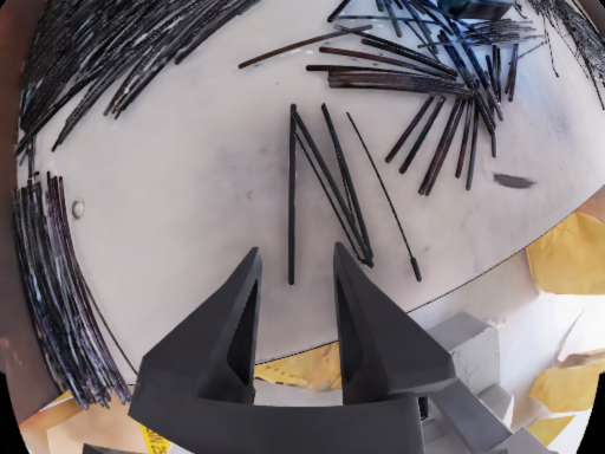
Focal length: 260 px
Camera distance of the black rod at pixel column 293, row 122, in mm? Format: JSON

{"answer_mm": 136}

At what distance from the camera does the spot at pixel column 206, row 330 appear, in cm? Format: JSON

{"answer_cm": 6.5}

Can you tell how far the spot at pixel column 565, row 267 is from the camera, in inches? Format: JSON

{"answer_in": 26.5}

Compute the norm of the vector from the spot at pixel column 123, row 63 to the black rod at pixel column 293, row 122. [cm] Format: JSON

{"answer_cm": 16.3}

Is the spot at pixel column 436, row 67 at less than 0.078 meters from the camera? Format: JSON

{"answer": false}

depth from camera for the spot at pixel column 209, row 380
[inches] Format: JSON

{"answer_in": 2.1}

